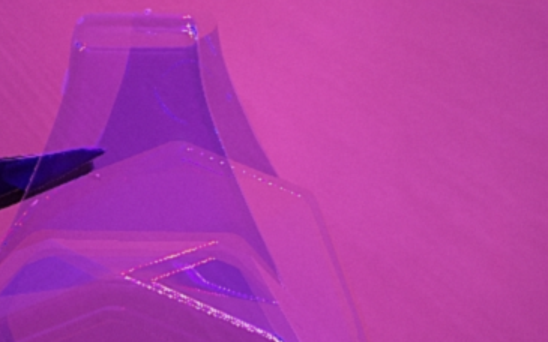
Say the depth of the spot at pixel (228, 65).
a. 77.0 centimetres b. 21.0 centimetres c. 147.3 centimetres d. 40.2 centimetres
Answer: d.
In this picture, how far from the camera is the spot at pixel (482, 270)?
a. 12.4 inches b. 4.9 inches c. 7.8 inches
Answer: a.
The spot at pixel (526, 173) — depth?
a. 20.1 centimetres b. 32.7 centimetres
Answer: b.
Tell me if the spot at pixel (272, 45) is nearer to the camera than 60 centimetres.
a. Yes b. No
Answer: a.
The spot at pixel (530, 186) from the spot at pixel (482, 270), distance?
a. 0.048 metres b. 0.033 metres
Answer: b.
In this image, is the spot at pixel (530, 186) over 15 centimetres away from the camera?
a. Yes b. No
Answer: a.
